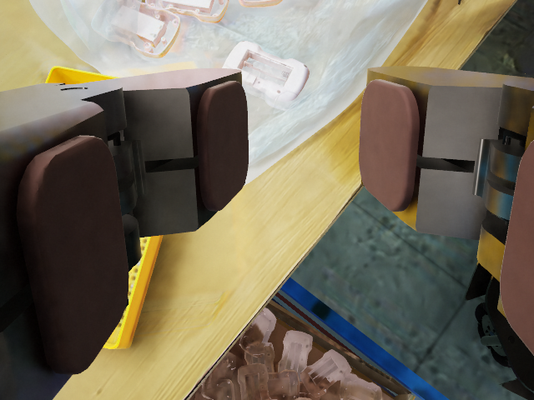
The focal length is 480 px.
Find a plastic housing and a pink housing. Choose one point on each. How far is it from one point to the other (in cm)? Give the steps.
Plastic housing: pixel (292, 82), depth ≈ 49.2 cm
Pink housing: pixel (154, 27), depth ≈ 51.5 cm
Gap in the image plane ≈ 15.9 cm
Depth gap = 51.5 - 49.2 = 2.3 cm
Straight-line distance = sqrt(gap in the image plane^2 + depth gap^2) = sqrt(15.9^2 + 2.3^2) = 16.1 cm
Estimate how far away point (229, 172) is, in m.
0.124
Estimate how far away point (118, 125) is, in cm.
9.0
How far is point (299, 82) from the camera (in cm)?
49.2
